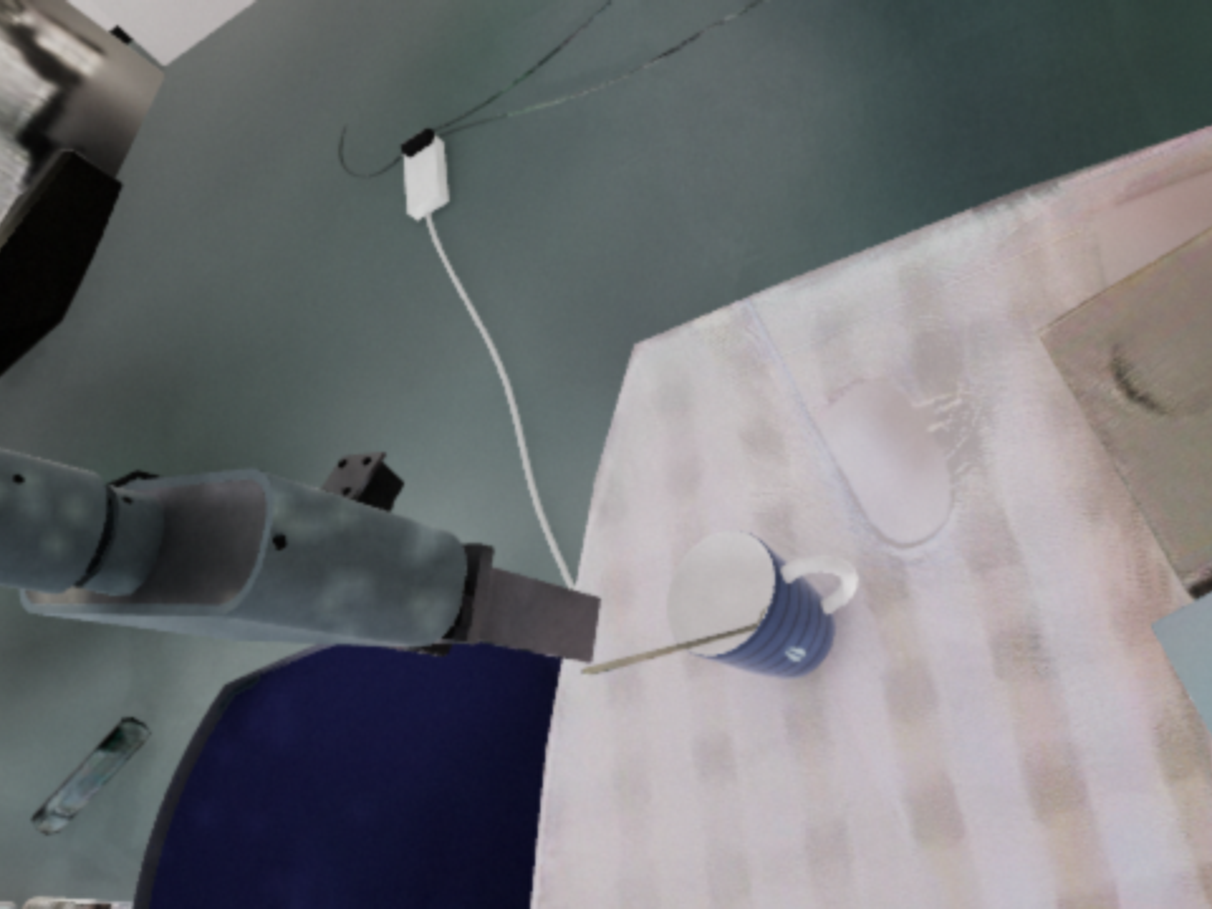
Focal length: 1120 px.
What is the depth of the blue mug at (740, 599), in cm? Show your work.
True span ≈ 10.7 cm
Opposite edges: (672, 580), (835, 627)
Apparent span = sqrt((835 - 672)^2 + (627 - 580)^2) = 170 px
Depth = focal length * true span / apparent span = 1120 * 10.7 / 170 = 70.5 cm
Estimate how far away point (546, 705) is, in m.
1.06
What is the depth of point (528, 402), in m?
2.23
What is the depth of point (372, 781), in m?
0.96
